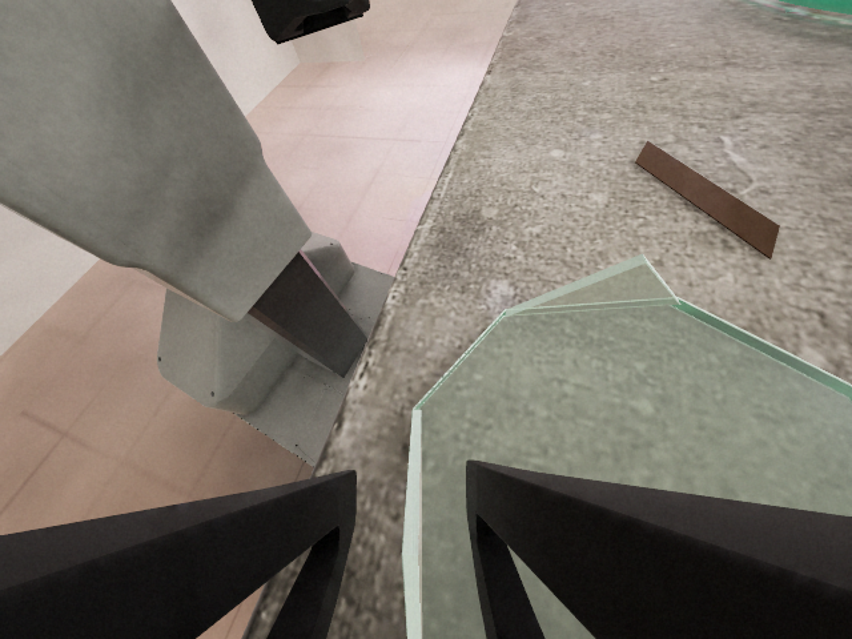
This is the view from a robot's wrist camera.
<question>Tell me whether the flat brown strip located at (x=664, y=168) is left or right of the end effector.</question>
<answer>Right</answer>
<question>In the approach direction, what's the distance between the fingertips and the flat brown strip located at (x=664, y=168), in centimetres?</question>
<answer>5.9 centimetres</answer>
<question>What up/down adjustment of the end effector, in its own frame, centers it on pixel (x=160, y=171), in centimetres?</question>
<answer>Up by 18.0 centimetres</answer>
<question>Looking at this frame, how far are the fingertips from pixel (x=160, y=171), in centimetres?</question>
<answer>31.9 centimetres</answer>
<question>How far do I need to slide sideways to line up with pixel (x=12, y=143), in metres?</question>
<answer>Left by 0.249 metres</answer>
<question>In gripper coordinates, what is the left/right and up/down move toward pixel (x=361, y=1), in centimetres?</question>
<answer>Left by 3.2 centimetres, then up by 23.0 centimetres</answer>
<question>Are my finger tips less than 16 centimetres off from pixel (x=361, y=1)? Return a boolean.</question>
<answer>False</answer>
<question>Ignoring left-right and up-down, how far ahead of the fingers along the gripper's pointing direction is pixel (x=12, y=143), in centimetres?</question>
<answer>8.3 centimetres</answer>
